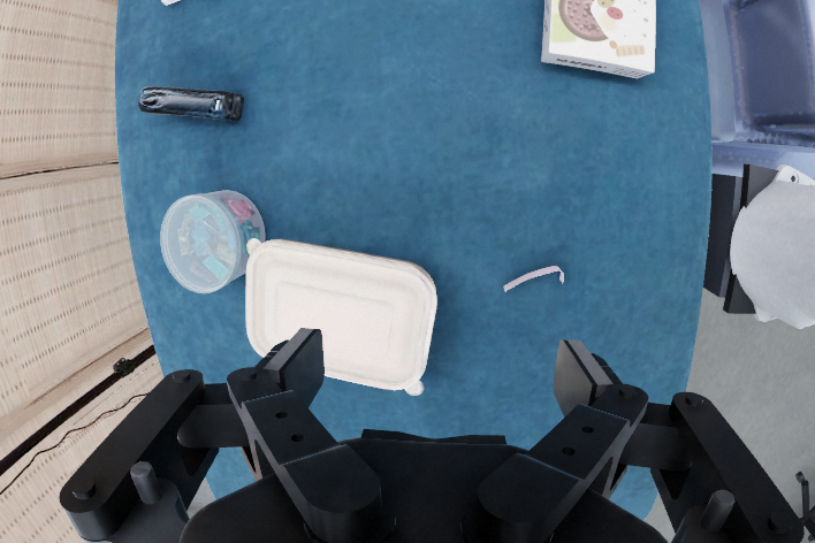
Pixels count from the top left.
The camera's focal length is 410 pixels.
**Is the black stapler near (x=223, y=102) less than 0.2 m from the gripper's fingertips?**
no

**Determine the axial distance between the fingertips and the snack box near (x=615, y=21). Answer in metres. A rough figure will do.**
The approach-axis offset between the TCP and the snack box near (x=615, y=21) is 0.21 m.

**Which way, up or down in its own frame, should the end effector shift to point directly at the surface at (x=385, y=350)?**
To aim directly at the surface at (x=385, y=350), the end effector must shift, in its own frame, down.

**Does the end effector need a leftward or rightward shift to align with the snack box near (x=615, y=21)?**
The lateral correction needed for the snack box near (x=615, y=21) is to the right.

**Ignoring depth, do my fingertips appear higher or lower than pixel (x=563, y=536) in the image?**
In the image, the fingertips appear higher than pixel (x=563, y=536).

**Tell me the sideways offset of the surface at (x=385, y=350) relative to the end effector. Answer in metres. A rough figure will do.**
I need to move sideways to line up with the surface at (x=385, y=350), and the move is 0.06 m left.

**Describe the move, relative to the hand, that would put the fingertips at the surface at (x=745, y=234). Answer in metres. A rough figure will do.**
My fingers reach the surface at (x=745, y=234) once I move 0.32 m right, 0.02 m up and 0.22 m forward.

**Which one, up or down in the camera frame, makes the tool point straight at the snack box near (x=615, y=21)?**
To aim directly at the snack box near (x=615, y=21), the end effector must shift, in its own camera frame, up.

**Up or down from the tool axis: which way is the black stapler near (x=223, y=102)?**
In gripper coordinates, the vertical direction toward the black stapler near (x=223, y=102) is up.

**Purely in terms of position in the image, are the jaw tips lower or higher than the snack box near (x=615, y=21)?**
The jaw tips are lower in the image.

